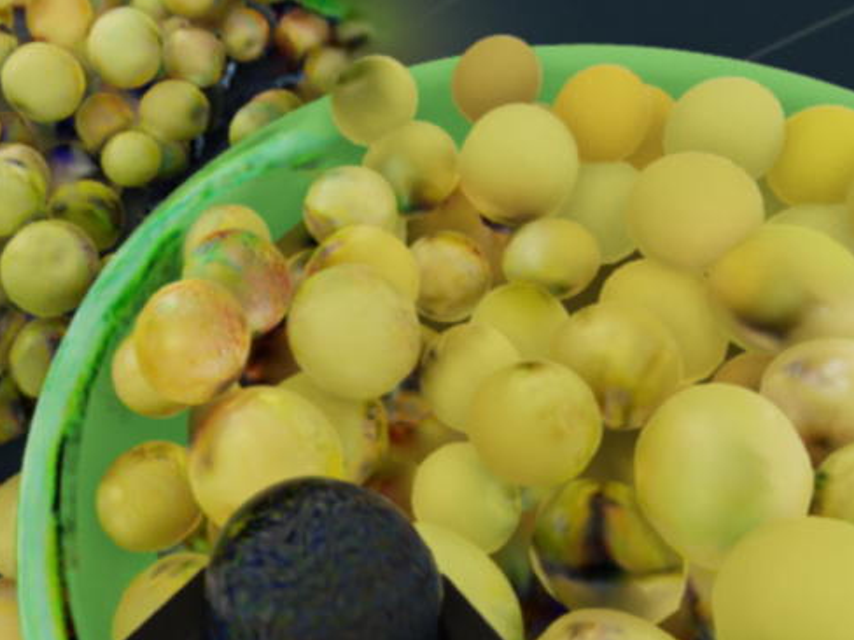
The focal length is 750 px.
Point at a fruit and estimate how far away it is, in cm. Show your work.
Position in the image: (338, 626)
Edge pixels: (204, 585), (438, 615)
Span in pixels = √((438 - 204)² + (615 - 585)²) = 236 px
Physical span ≈ 2.8 cm
Distance from the camera = focal length · physical span / span in pixels = 750 · 2.8 / 236 = 8.9 cm
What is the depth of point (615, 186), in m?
0.228
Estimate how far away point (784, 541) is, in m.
0.121
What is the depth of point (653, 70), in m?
0.254
